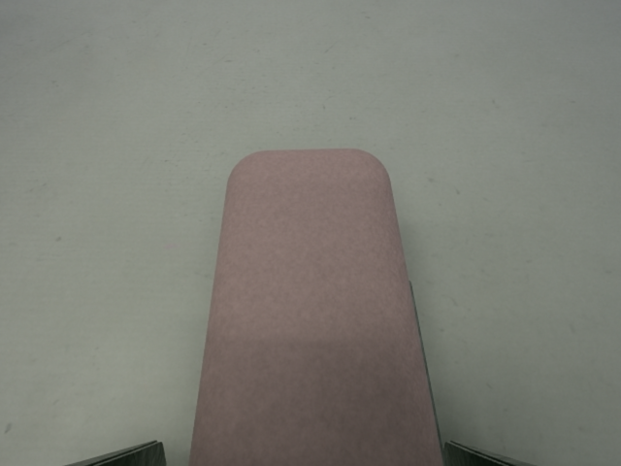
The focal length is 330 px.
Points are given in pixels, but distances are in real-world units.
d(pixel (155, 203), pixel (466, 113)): 207mm
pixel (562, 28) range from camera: 277mm
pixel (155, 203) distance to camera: 188mm
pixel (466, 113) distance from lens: 225mm
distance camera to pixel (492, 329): 150mm
